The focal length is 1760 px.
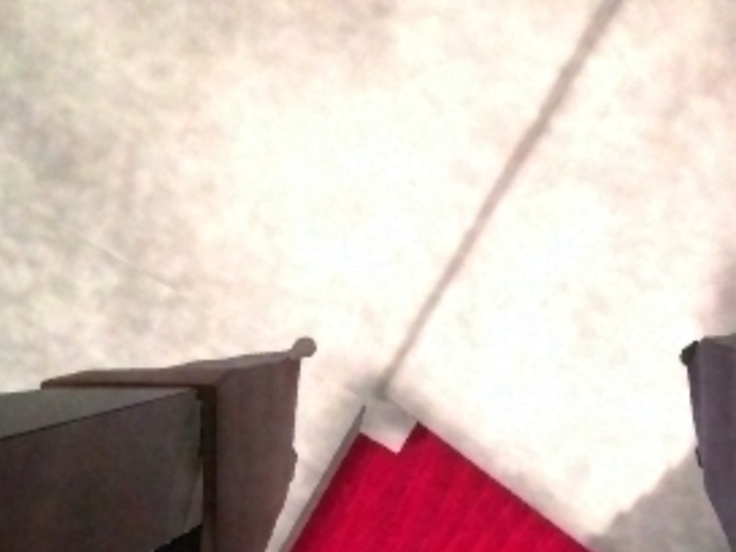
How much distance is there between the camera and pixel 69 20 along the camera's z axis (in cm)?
20.7

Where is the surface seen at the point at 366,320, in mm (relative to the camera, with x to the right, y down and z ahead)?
(0, 5, 212)

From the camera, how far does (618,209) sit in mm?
199

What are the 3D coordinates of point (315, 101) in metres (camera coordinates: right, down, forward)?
(-0.006, -0.020, 0.204)

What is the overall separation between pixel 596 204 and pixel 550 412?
1.06 inches

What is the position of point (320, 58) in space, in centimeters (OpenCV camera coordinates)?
(-0.5, -2.5, 20.2)

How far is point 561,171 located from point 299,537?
0.063 metres

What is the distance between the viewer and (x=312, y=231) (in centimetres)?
20.9

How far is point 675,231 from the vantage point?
0.199 meters

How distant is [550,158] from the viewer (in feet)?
0.654

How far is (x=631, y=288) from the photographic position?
202 mm

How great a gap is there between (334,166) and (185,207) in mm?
19

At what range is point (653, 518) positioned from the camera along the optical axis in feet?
0.695

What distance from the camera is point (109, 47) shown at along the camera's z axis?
207mm

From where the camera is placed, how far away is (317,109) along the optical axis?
0.204 m
